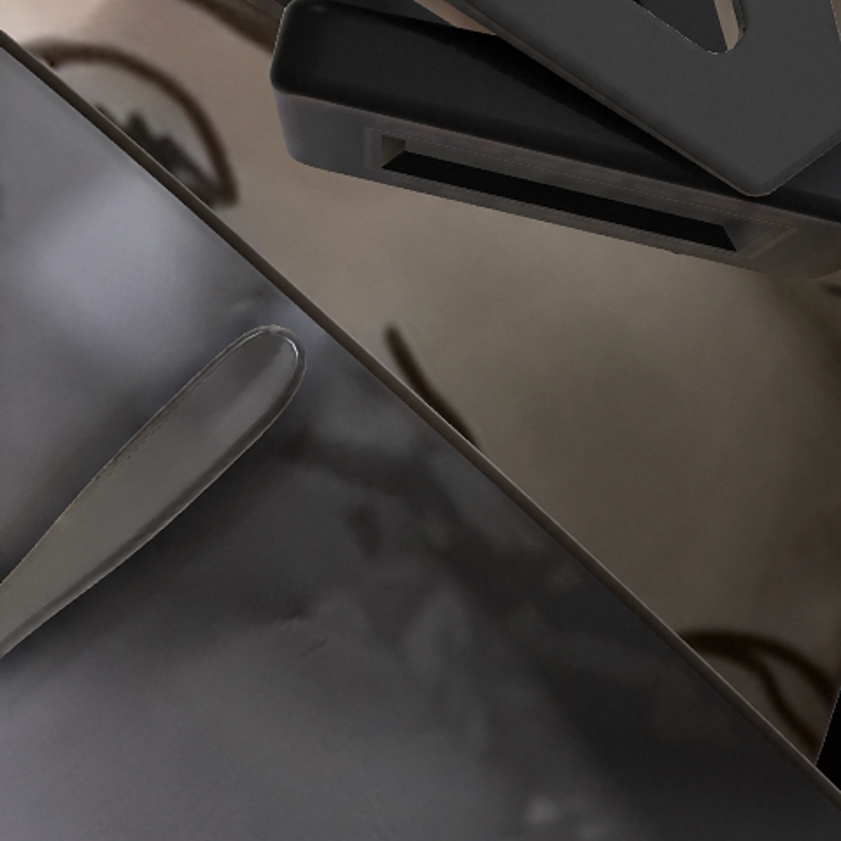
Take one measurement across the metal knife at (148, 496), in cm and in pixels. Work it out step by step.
True size ~ 1.5 cm
Endpoints: (111, 459), (172, 520)
Size in pixels = sqrt((172 - 111)**2 + (520 - 459)**2) = 86 px
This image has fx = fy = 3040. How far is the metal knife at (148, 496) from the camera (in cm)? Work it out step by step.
Depth = focal length * true size / size in pixels = 3040 * 1.5 / 86 = 53.0 cm
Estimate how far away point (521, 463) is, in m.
0.787
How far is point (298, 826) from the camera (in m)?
0.539
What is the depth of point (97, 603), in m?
0.538
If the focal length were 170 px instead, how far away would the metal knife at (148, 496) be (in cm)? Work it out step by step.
Depth = focal length * true size / size in pixels = 170 * 1.5 / 86 = 3.0 cm
